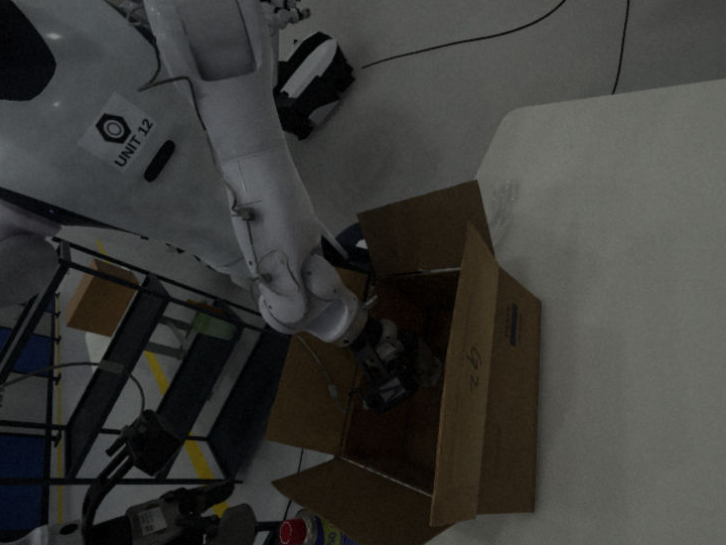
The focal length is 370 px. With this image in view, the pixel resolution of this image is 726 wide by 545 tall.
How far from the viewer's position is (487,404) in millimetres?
450

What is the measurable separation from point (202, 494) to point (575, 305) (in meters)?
0.577

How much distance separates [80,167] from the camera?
18.84 inches

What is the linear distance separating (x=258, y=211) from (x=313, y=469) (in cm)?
37.7

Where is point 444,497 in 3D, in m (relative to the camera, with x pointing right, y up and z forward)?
(0.076, -0.209, 0.341)

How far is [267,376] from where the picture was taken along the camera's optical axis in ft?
6.460

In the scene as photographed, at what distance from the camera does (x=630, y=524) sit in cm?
43.8

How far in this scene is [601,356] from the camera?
52.5 centimetres

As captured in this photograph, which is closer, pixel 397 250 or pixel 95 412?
pixel 397 250

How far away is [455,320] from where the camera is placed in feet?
1.267

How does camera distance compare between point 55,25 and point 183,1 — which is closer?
point 183,1

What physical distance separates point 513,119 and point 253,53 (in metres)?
0.613

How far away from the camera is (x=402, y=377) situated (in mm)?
471

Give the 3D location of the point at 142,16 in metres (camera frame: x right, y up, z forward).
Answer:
(-0.321, 0.372, 0.540)

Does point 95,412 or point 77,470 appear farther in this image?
point 95,412

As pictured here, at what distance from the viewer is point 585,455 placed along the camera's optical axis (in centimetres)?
49.3

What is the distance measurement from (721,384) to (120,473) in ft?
2.158
